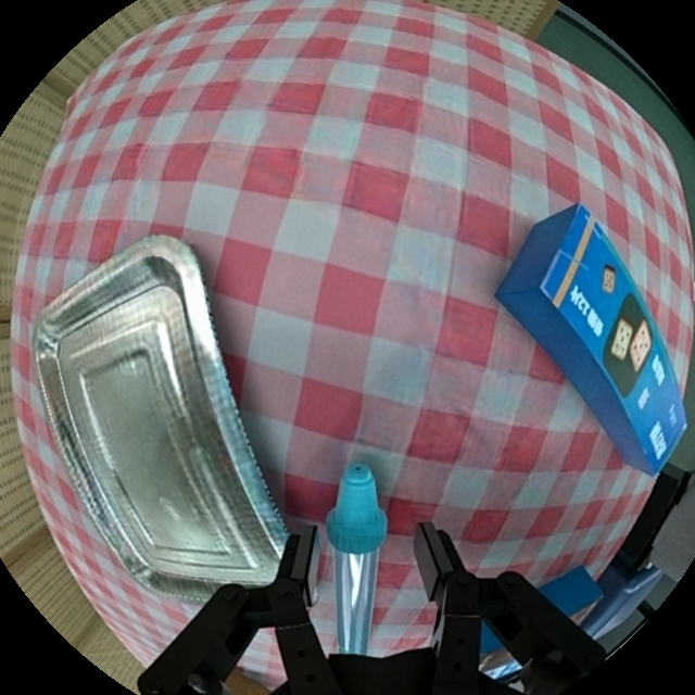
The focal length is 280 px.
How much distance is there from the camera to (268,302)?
0.14m

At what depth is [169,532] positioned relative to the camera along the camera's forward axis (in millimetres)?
145

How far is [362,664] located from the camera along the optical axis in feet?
0.14

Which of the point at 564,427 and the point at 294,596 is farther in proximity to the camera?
the point at 564,427

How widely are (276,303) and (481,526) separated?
7.47 inches

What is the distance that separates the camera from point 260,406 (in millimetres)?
139

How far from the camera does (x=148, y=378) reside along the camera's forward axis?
0.14 metres

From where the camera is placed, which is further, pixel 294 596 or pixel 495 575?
pixel 495 575

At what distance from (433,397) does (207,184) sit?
0.571 ft

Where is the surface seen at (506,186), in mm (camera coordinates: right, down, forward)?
(94, -95, 128)

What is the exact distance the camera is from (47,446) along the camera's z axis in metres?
0.15

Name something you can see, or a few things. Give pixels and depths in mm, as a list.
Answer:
- silver metal tray (142, 313): 131 mm
- blue cookie pack (566, 261): 88 mm

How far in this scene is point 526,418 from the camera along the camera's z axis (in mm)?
140

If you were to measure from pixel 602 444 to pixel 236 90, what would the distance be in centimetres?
36.7

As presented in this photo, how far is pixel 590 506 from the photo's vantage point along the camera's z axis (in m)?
0.15

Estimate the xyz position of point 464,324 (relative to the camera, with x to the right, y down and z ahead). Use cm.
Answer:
(6.0, -1.2, 13.5)

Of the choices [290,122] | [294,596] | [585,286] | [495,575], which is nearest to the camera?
[294,596]

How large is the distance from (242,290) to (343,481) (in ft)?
0.35
